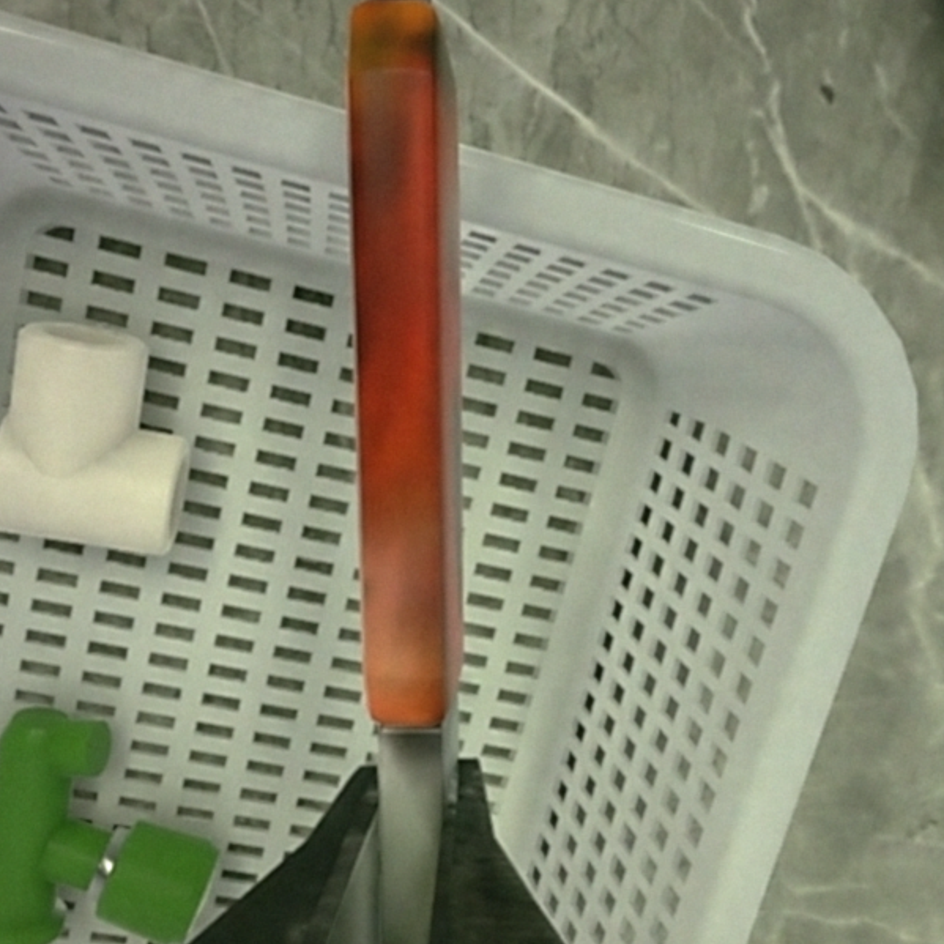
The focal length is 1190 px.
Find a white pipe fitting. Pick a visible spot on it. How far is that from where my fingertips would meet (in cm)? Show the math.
Where the fingertips would meet: at (428, 831), depth ≈ 20.6 cm
White pipe fitting: at (128, 494), depth ≈ 31.9 cm
Forward = object depth - fingertip depth = 31.9 - 20.6 = 11.3 cm
Right of the fingertips ≈ -9.3 cm
Down from the fingertips ≈ -5.6 cm
Straight-line distance = sqrt(forward^2 + right^2 + down^2) = sqrt(11.3^2 + (-9.3)^2 + (-5.6)^2) = 15.7 cm
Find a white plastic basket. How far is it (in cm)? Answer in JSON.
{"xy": [773, 322], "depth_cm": 27.6}
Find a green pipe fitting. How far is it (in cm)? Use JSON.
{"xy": [24, 856], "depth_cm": 35.3}
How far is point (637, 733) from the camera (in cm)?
34.5
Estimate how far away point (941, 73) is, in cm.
35.8
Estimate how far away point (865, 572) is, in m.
0.28
